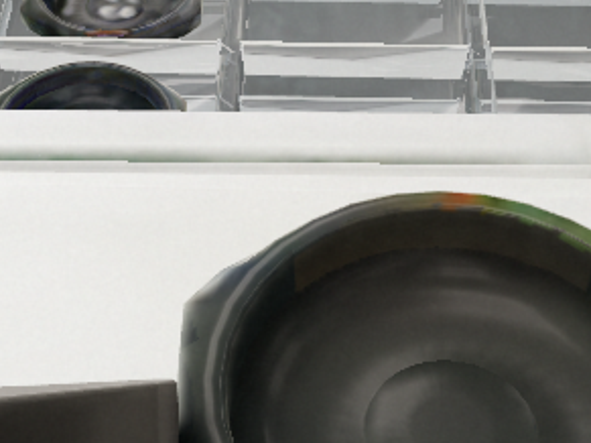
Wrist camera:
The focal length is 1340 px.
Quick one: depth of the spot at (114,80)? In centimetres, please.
36.9 centimetres
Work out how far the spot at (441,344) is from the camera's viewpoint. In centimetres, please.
14.0 centimetres
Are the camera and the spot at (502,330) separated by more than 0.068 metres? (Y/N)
Y
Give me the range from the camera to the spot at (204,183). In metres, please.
0.280 metres
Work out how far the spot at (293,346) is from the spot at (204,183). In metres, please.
0.145 metres
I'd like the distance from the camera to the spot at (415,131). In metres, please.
0.286 metres
